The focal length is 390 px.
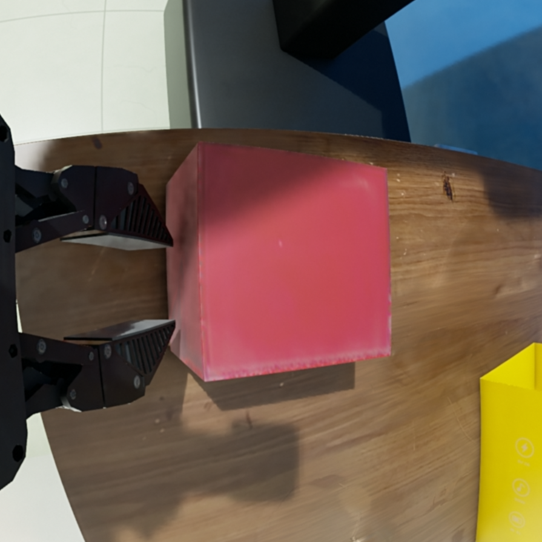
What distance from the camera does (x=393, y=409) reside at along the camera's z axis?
327 millimetres

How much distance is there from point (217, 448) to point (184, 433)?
2.8 centimetres

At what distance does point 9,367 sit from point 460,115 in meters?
1.208

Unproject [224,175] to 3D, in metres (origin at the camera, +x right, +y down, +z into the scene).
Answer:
(-0.021, -0.044, 0.177)

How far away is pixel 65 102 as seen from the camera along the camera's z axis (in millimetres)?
894

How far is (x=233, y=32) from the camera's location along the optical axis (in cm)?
75.6

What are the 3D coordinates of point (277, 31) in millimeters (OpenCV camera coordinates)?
(11, -559, 799)

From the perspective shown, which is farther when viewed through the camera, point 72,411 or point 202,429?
point 202,429

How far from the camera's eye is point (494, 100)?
2.888 feet

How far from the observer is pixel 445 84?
1.024 m

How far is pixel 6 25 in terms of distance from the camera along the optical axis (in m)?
0.807

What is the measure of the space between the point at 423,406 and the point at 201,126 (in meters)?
0.630

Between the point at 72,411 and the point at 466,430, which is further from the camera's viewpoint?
the point at 466,430

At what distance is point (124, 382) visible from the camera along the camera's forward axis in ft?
0.477

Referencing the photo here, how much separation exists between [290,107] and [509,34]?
65.0 cm

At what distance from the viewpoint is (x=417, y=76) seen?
1119mm

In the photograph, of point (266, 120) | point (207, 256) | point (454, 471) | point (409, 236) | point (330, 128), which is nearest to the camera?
point (207, 256)
